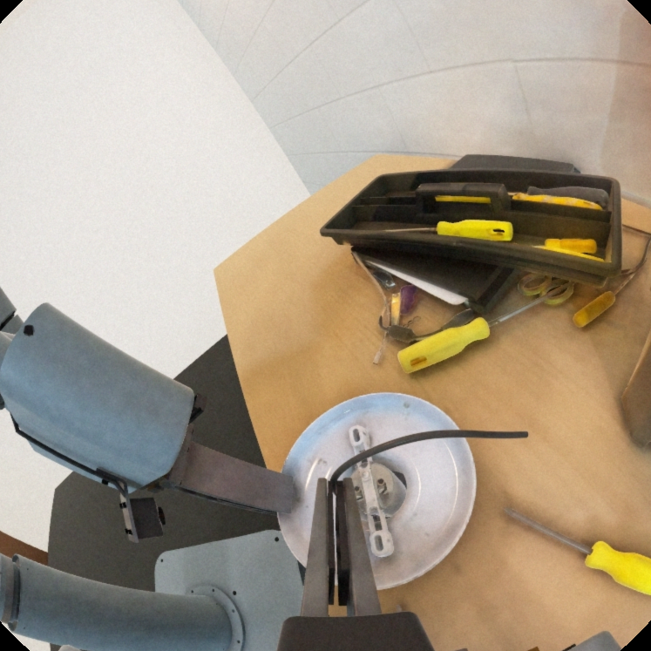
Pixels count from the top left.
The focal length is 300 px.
### At what distance from the camera does the yellow screwdriver at (529, 522) appear? Measure in m. Format: JSON
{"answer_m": 0.139}

### What is the distance between the camera and the point at (154, 520)? Measure in m. Format: JSON
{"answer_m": 0.126}

### Find the distance between the amber screwdriver at (579, 322) and the camera. Measure in m. Format: JSON
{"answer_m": 0.205}

